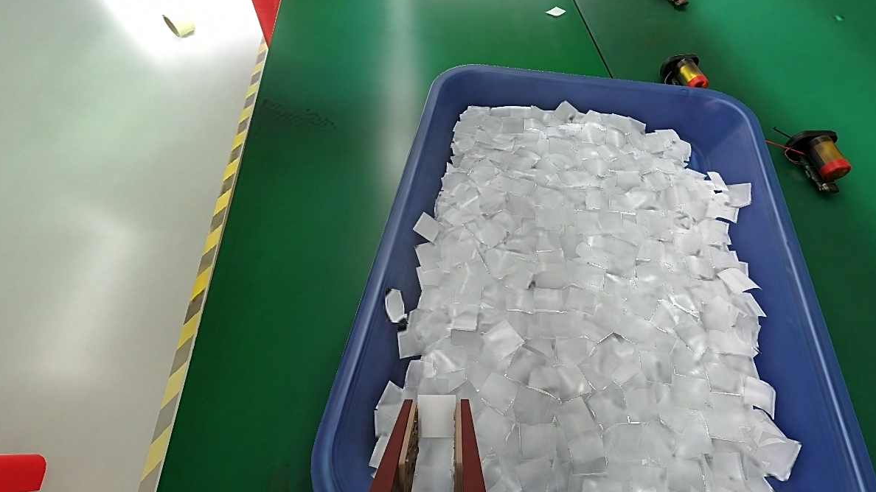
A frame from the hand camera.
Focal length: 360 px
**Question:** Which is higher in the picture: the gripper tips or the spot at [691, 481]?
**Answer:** the gripper tips

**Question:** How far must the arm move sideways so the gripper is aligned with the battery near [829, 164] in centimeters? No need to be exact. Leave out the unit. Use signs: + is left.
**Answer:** -29

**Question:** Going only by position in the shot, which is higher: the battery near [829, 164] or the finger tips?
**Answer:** the battery near [829, 164]

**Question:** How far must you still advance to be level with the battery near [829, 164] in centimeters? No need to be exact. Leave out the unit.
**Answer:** 15

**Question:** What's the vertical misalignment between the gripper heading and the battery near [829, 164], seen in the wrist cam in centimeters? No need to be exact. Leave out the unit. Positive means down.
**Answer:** -13

